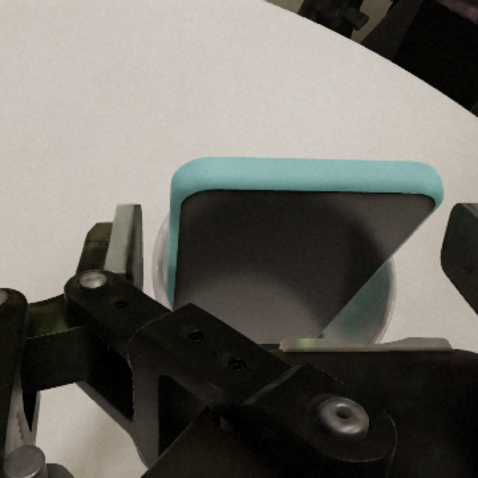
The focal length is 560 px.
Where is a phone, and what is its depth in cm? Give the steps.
Location: (288, 263)
Edge pixels: (168, 248), (394, 253)
Size in the image = √((394 - 168)² + (253 - 248)²) = 226 px
Actual size ≈ 6.9 cm
Depth = focal length × actual size / size in the image = 560 × 6.9 / 226 = 17.1 cm
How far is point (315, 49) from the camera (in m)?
0.36
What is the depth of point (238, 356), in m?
0.09
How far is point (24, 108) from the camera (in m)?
0.33
